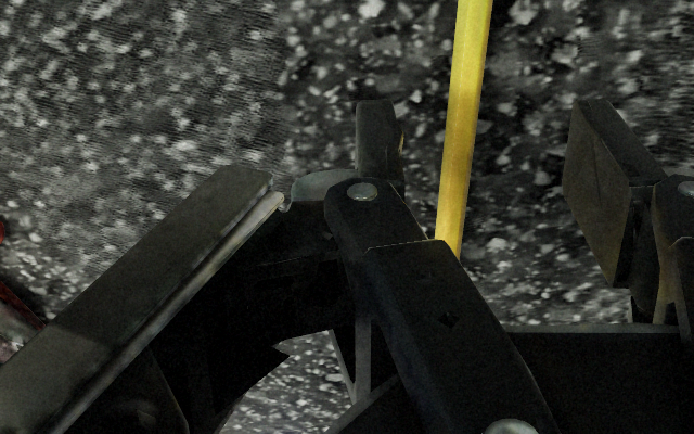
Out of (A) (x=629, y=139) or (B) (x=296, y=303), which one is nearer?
(B) (x=296, y=303)

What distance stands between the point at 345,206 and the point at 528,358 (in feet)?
0.127

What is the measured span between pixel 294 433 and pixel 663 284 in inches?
7.93

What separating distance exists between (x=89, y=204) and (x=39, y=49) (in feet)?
0.154

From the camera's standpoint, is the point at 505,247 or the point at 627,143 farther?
the point at 505,247

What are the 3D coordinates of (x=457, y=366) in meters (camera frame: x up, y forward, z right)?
(-0.016, 0.086, 0.011)

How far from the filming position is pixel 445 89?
0.644ft

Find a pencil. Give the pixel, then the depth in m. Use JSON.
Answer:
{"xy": [459, 152], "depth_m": 0.200}

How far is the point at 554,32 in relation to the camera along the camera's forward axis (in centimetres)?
18.6

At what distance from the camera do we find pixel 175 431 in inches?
3.27

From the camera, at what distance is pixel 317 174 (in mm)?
144

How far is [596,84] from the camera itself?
195mm

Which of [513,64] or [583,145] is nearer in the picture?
[583,145]

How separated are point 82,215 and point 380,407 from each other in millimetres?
153

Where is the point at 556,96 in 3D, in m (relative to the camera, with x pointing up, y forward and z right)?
(0.029, 0.198, 0.050)

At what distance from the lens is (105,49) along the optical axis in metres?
0.189

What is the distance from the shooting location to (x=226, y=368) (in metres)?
0.129

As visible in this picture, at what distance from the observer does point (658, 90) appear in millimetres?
197
